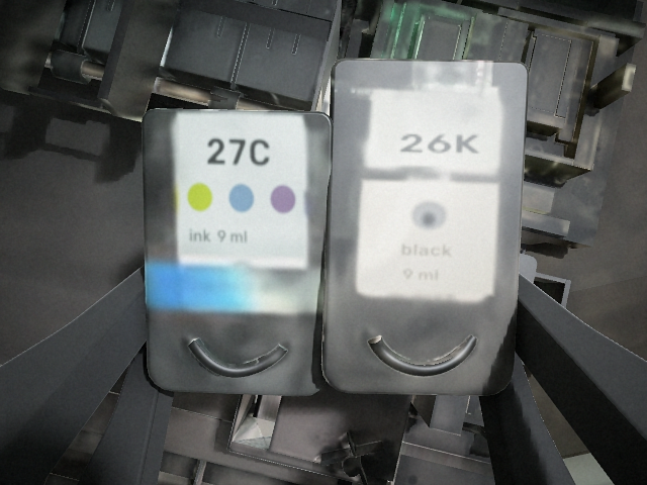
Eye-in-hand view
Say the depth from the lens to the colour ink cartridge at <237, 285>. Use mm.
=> About 86mm
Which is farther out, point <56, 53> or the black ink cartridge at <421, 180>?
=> Point <56, 53>
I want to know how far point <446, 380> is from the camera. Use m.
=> About 0.083m
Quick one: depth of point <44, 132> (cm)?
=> About 19.1cm
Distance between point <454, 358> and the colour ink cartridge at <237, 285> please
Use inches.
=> About 1.5in
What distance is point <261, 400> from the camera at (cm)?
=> About 17.2cm
